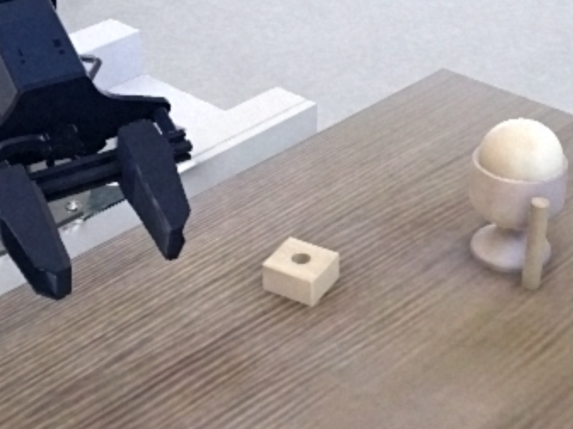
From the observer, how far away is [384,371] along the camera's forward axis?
489 mm

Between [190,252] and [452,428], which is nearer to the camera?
[452,428]

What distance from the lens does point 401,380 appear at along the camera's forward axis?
48.4 centimetres

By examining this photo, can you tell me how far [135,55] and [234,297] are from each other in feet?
1.216

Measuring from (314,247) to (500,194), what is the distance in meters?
0.098

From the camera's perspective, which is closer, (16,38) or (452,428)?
(16,38)

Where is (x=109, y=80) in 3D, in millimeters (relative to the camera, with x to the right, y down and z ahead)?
(-145, -110, 840)

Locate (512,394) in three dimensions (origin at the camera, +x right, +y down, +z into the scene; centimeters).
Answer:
(10.1, 8.0, 47.6)

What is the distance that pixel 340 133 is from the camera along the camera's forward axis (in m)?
0.680

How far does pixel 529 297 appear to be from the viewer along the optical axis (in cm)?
53.4

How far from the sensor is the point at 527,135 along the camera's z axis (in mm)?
518

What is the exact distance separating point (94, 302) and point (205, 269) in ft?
0.205

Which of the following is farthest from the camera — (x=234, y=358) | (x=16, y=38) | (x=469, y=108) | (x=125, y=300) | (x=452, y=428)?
(x=469, y=108)

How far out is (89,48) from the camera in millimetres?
815

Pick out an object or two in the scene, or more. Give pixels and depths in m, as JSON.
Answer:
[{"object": "wooden egg cup", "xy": [510, 245], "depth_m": 0.552}, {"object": "small wooden block", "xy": [295, 263], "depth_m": 0.545}, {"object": "thin wooden peg", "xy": [539, 223], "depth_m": 0.516}, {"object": "wooden ball", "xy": [538, 143], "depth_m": 0.516}]

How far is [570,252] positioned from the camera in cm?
56.5

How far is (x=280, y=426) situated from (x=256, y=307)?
84mm

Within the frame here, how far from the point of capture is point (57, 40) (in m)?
0.395
